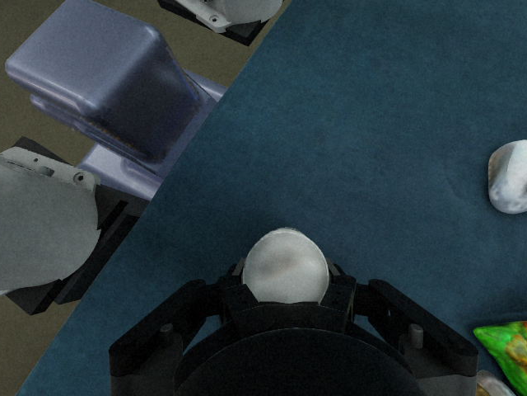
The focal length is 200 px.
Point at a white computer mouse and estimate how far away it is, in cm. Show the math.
Position in the image: (516, 162)
Edges: (519, 140), (519, 212)
Apparent size = 212 - 140 = 72 px
Physical size ≈ 9.8 cm
Depth = focal length * physical size / apparent size = 200 * 9.8 / 72 = 27.2 cm
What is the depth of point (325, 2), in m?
0.380
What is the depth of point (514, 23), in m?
0.355
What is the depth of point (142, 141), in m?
0.410
